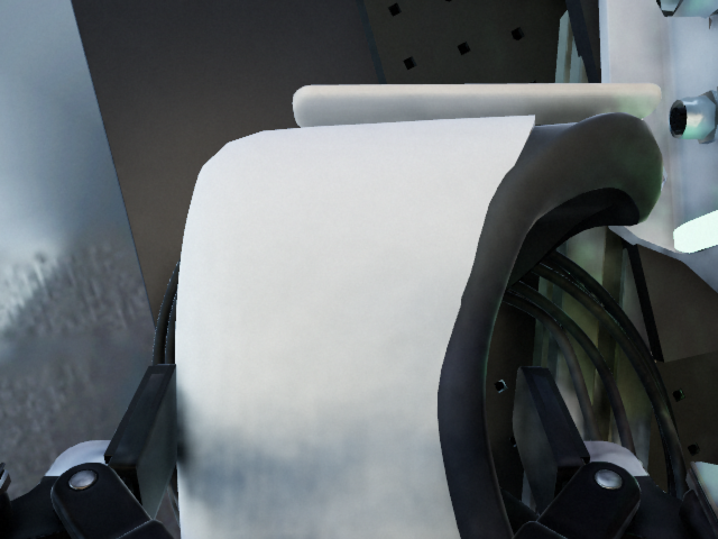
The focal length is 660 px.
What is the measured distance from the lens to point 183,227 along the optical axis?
0.311 meters

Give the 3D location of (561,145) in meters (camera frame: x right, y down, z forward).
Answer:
(0.051, -0.031, 0.166)

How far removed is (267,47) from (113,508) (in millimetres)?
245

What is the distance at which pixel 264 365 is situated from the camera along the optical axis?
151 mm

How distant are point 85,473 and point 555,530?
0.088 metres

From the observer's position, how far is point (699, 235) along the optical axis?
22.6 centimetres

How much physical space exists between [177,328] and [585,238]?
0.549ft

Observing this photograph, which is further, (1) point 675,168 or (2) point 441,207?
(1) point 675,168

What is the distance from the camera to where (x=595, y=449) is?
14.0cm

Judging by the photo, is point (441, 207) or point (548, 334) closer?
point (441, 207)

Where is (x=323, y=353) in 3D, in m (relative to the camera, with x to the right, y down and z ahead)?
(-0.008, 0.019, 0.152)

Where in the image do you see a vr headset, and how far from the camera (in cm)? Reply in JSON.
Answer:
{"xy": [313, 290], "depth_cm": 15.4}

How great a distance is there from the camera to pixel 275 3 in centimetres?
31.3

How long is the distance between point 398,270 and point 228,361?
4.5 centimetres

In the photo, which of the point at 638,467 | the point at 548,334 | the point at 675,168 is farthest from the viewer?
the point at 548,334

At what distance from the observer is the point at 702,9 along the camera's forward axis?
0.204 meters

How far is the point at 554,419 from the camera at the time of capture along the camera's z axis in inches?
5.73

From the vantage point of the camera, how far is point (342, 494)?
0.490 feet
